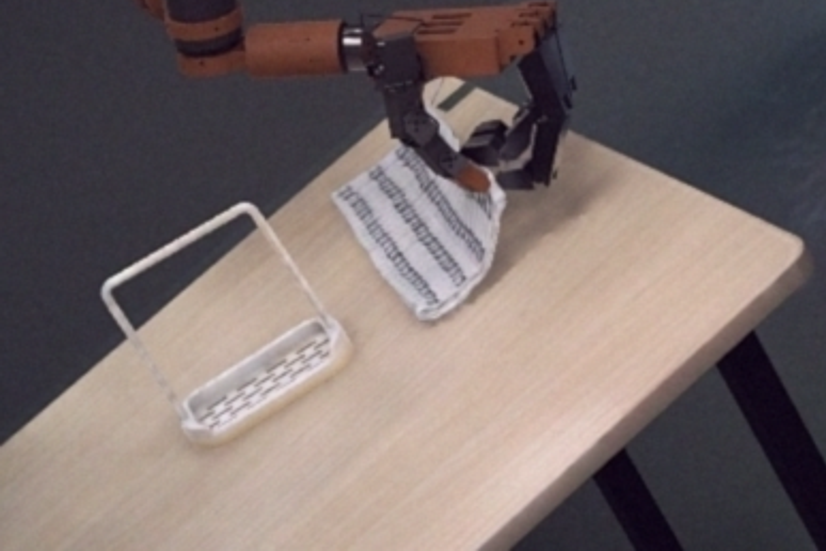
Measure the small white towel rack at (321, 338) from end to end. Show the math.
True span ≈ 16.0 cm
Edges: (151, 371), (304, 277)
Span in the image = √((304 - 151)² + (371 - 277)²) = 180 px
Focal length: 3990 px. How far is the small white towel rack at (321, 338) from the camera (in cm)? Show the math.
Depth = focal length · true span / span in the image = 3990 · 16.0 / 180 = 354.7 cm
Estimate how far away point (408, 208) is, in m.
3.737
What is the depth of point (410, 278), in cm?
365.1
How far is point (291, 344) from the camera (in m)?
3.638
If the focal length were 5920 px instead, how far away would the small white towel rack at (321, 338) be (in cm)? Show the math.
Depth = focal length · true span / span in the image = 5920 · 16.0 / 180 = 526.2 cm
